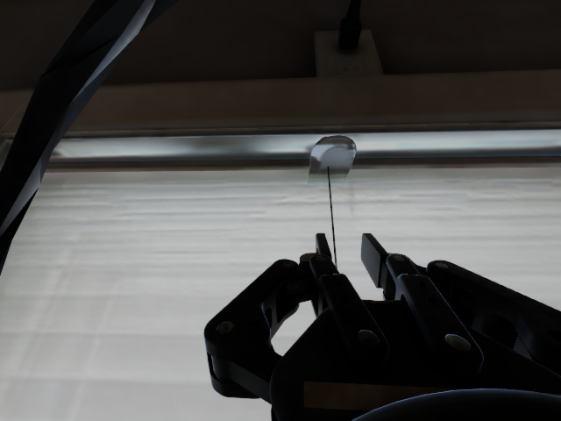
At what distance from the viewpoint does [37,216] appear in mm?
240

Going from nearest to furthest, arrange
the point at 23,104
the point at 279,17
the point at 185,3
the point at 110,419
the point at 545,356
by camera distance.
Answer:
the point at 545,356 < the point at 110,419 < the point at 23,104 < the point at 279,17 < the point at 185,3

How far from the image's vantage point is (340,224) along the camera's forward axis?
0.22 metres

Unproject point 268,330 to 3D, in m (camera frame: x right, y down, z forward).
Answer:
(-0.004, 0.042, 0.078)

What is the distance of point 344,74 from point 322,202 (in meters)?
0.16

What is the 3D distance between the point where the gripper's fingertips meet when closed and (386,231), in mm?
71

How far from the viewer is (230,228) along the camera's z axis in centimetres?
22.1

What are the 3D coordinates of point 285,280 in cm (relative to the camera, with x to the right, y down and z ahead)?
(0.2, 3.4, 10.9)

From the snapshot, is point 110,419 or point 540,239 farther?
point 540,239

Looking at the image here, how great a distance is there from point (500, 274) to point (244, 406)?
0.23 metres

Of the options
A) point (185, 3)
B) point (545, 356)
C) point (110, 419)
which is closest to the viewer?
point (545, 356)

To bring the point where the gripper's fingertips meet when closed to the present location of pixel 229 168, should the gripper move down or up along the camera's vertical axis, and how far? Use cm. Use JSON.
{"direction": "up", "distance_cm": 7.4}

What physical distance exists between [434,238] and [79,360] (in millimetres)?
312

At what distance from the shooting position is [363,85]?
0.785 ft

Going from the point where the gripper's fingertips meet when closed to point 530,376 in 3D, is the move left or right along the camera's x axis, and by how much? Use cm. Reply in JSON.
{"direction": "right", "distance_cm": 2.2}

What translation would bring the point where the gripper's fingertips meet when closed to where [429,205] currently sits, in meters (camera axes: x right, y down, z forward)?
(0.103, -0.031, 0.055)

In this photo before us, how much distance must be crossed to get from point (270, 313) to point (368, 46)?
0.35 metres

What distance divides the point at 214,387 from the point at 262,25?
43.4 centimetres

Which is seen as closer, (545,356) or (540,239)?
(545,356)

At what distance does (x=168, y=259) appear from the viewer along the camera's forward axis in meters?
0.21

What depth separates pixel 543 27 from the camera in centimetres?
30.1

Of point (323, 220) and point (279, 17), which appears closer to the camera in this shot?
point (323, 220)

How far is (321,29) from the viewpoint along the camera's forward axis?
1.075 ft

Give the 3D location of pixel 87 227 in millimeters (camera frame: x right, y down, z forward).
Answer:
(-200, 18, 230)

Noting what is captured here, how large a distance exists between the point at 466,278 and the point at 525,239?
6.76 inches

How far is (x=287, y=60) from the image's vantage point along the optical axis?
29.7 centimetres

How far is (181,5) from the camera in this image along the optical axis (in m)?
0.39
